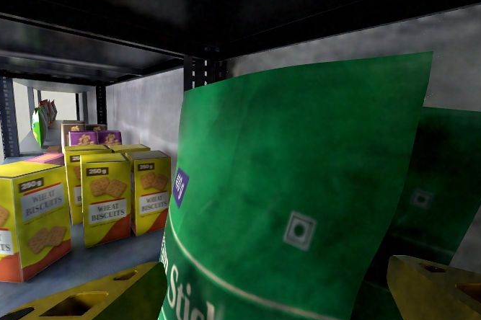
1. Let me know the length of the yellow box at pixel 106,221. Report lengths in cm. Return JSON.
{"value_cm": 18.1}
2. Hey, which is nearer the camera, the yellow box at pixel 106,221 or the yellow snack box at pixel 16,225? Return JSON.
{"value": "yellow snack box"}
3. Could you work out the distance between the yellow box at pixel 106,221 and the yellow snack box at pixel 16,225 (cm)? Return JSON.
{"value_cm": 13.0}
